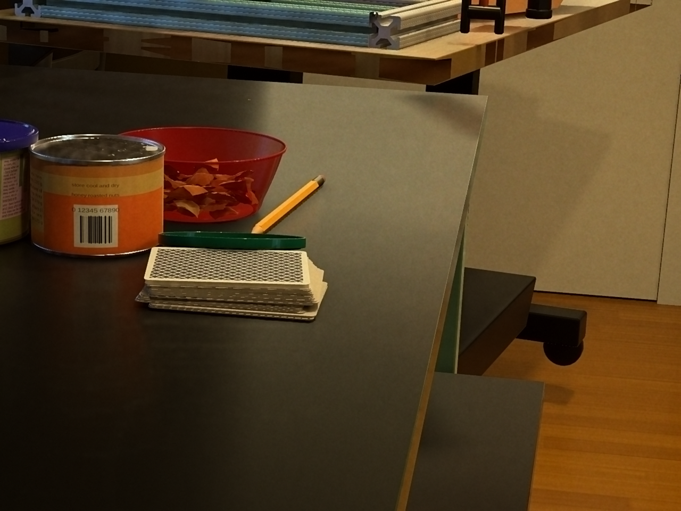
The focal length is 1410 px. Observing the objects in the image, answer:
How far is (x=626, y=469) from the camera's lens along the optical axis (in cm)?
240.8

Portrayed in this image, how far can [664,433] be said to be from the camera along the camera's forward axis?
8.430 ft

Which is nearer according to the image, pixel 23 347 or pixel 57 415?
pixel 57 415

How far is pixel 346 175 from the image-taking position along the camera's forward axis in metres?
1.109

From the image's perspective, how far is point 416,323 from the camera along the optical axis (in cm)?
75.8

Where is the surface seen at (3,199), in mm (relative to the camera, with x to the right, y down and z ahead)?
(-207, -34, 863)

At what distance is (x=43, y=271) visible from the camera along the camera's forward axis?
822 mm

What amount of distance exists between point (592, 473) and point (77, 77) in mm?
1247

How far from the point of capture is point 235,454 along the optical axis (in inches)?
22.90

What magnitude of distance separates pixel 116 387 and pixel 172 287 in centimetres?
12.3

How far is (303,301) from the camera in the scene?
2.499ft

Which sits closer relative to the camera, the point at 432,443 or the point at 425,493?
the point at 425,493

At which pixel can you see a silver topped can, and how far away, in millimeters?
(79, 191), 840 millimeters

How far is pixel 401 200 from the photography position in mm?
1036

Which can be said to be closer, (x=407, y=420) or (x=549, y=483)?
(x=407, y=420)

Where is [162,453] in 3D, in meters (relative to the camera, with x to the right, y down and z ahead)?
(-0.074, 0.081, 0.580)

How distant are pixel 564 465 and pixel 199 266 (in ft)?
5.653

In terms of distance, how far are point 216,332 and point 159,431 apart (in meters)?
0.133

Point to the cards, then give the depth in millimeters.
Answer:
(233,262), 802 millimeters

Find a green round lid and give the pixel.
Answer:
(207, 240)

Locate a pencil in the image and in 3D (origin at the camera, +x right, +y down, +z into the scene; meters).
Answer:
[315,185], at (-0.018, -0.052, 1.047)
